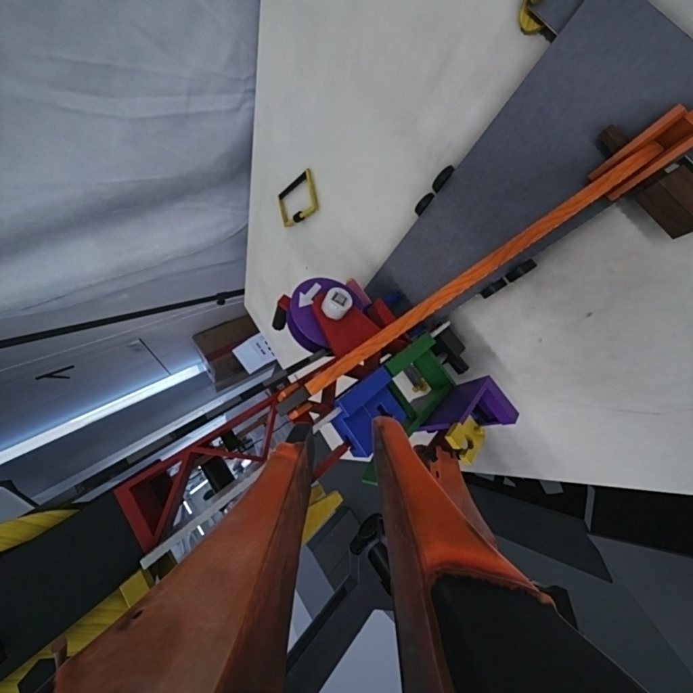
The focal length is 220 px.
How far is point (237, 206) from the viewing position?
22.75 inches

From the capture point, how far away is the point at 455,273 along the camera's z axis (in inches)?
8.81

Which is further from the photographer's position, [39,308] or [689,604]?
[39,308]

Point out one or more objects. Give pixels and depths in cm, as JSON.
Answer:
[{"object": "purple l-shaped toy", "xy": [442, 415], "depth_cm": 17.9}, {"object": "long red truss", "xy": [120, 540], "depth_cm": 9.5}, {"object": "long orange beam", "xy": [411, 317], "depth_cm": 12.5}]

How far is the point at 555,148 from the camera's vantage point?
0.145m

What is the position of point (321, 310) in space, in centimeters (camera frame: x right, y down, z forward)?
(-2.2, -3.1, 18.7)

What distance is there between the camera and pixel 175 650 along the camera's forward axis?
1.16 inches

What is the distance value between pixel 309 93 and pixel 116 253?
55.0 cm

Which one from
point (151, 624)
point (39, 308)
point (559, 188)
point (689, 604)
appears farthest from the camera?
point (39, 308)

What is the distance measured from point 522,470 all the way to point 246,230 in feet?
2.889

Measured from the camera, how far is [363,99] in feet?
0.782

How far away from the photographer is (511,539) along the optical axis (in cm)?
37.0

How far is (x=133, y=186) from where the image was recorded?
0.411 meters

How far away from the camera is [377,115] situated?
0.768 feet

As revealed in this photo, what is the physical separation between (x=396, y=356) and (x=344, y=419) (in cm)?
6.9

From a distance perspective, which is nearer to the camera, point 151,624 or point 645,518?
point 151,624

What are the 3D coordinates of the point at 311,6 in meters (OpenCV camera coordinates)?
(-0.038, -0.372, 0.238)

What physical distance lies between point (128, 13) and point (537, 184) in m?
0.510
